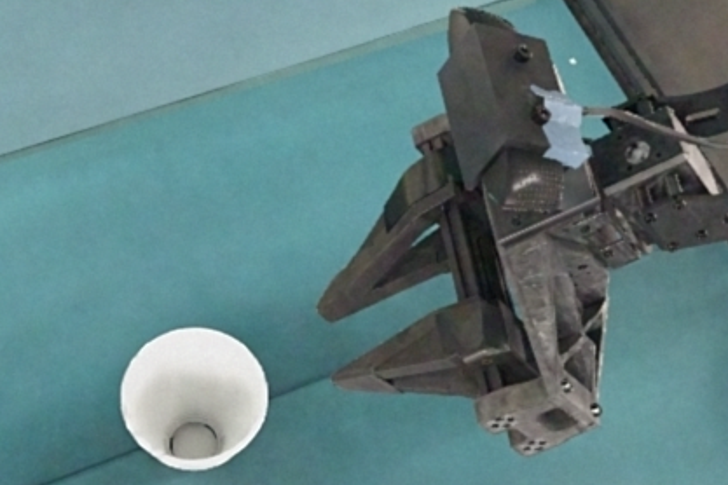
Side to side, the width of the white cup at column 171, row 389 is about 8.0 cm.
